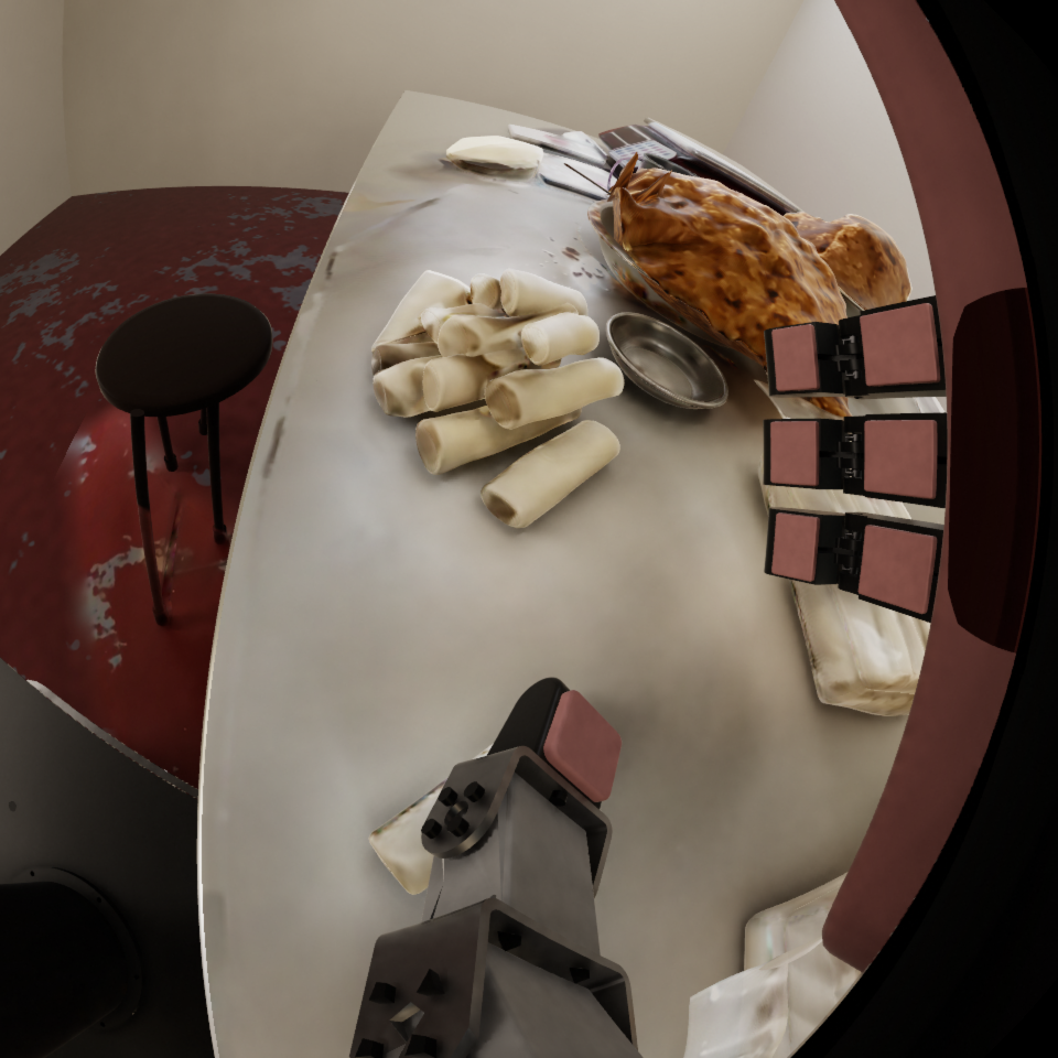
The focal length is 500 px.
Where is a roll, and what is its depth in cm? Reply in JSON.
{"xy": [525, 483], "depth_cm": 19.0}
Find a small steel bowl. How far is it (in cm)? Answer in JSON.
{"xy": [638, 338], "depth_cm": 30.6}
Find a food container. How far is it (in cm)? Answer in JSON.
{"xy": [614, 256], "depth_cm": 33.9}
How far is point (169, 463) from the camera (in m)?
1.024
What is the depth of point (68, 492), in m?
0.941
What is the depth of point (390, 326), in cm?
23.4
